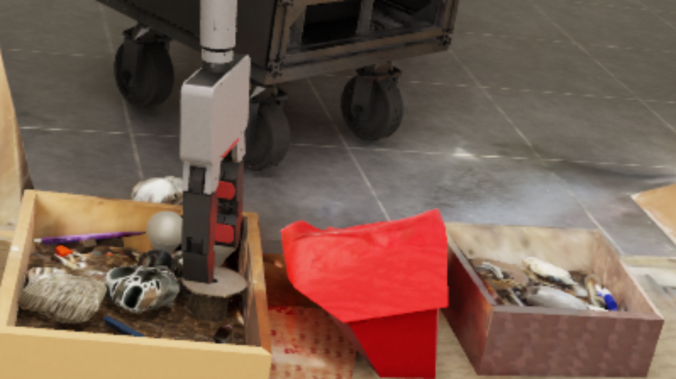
Along the camera's viewing axis, the red cloth bag seen at [353, 273] is 1.88 meters out.
Along the camera's viewing axis, the spot at [221, 122] is 1.78 meters out.
Along the camera's viewing axis, the spot at [26, 188] is 2.05 meters out.
Along the camera's viewing axis, the spot at [121, 208] is 2.03 meters out.
Along the camera's viewing axis, the spot at [522, 151] is 2.75 meters out.
Along the camera's viewing axis, the spot at [314, 234] is 1.98 meters out.
From where the picture was taken, the spot at [292, 295] is about 2.06 meters away.
